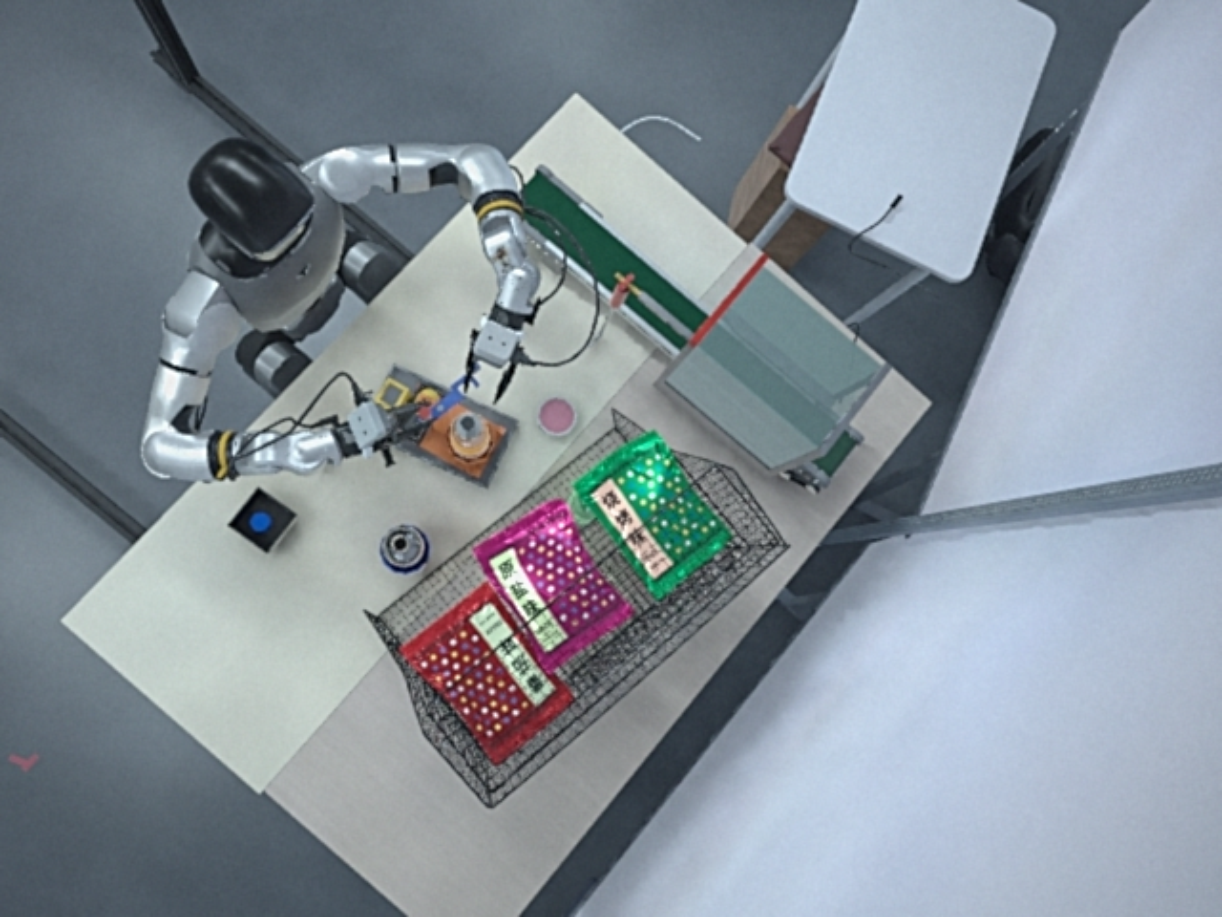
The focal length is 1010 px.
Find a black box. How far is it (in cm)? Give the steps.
Location: (270, 543)
Edges: (242, 505), (284, 536)
Span in the image = √((284 − 242)² + (536 − 505)²) = 52 px
Real span ≈ 8.2 cm
Depth = focal length × real span / span in the image = 1010 × 8.2 / 52 = 159.3 cm
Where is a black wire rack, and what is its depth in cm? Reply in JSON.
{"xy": [722, 562], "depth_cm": 153.2}
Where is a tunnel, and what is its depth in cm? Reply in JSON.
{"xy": [774, 350], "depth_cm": 144.8}
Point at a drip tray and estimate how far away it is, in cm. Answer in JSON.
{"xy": [482, 482], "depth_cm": 165.1}
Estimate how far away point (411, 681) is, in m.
1.41
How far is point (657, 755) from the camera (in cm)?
240.8
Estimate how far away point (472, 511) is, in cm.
164.6
